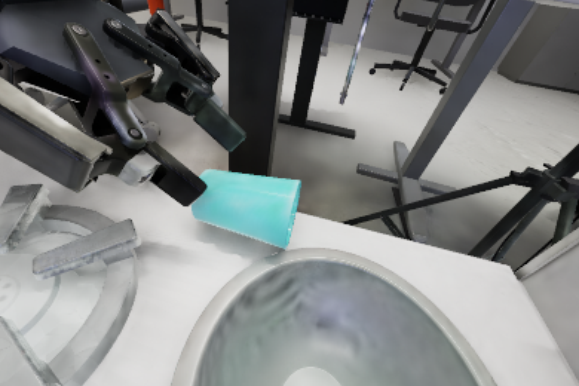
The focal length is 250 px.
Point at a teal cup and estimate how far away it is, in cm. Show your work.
Pixel: (275, 210)
Edges: (238, 232), (252, 175)
Apparent size = √((252 - 238)² + (232 - 175)²) = 59 px
Physical size ≈ 3.9 cm
Depth = focal length · physical size / apparent size = 250 · 3.9 / 59 = 16.5 cm
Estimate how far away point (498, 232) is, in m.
0.477
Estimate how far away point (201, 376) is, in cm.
12.3
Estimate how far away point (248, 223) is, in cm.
15.7
